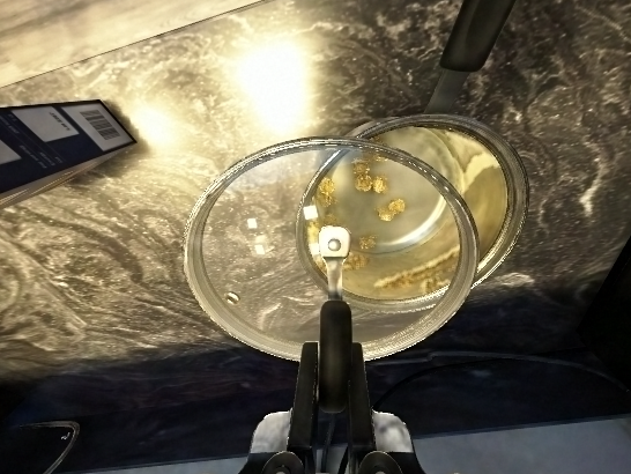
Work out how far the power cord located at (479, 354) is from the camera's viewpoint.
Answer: roughly 15.4 inches
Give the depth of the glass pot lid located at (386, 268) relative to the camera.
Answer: roughly 4.3 inches
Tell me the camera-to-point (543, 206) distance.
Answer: roughly 10.0 inches
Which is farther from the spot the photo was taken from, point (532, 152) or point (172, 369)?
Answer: point (172, 369)
